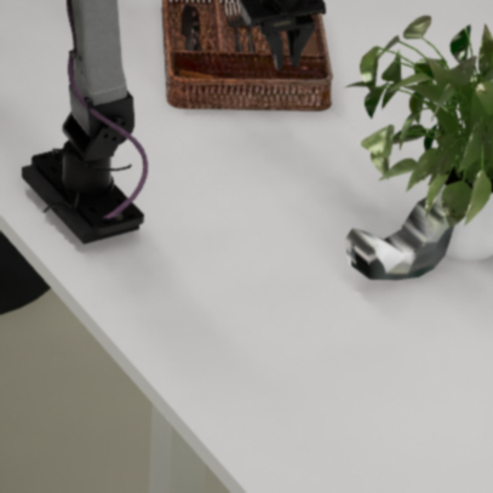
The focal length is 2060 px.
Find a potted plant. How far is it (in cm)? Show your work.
Pixel: (458, 182)
Edge pixels: (465, 260), (478, 52)
Size in the image = sqrt((478 - 465)**2 + (260 - 52)**2) = 208 px
Real size ~ 27.3 cm
Distance = focal length * real size / size in the image = 2060 * 27.3 / 208 = 270.4 cm
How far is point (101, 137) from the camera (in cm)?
262.4
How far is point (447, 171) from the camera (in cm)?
263.2
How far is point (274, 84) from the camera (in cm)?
296.9
